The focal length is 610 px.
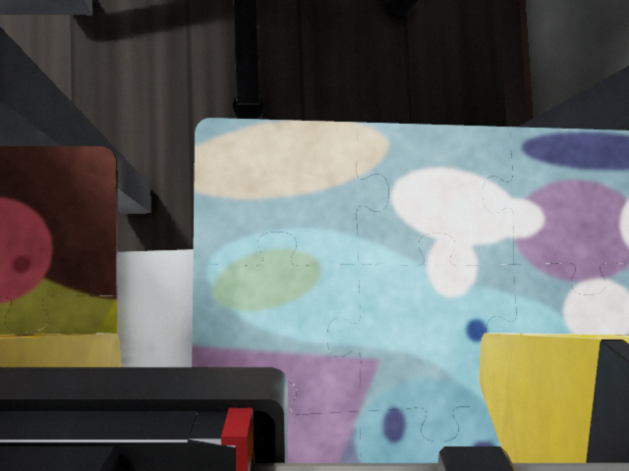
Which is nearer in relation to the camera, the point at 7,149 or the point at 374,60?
the point at 7,149

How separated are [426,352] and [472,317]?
0.02 metres

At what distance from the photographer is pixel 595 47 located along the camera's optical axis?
763 mm

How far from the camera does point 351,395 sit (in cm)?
19.1

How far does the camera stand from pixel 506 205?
0.662ft

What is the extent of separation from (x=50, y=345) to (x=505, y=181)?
0.481ft

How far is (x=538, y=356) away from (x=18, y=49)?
1.166 feet

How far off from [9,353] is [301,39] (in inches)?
36.17

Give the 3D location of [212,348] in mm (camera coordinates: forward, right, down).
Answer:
(187, -31, 35)

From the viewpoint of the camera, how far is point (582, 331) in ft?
0.66

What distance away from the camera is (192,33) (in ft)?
3.10

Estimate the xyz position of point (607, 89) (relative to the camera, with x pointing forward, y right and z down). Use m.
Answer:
(0.480, 0.230, -0.115)

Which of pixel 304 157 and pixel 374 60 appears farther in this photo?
pixel 374 60

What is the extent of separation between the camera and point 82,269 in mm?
184

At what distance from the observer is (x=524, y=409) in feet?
0.43

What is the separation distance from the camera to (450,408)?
194 millimetres

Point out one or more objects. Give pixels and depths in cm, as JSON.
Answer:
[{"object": "long black bar", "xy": [248, 50], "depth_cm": 85.8}]

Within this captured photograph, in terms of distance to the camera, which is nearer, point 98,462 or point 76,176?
point 98,462
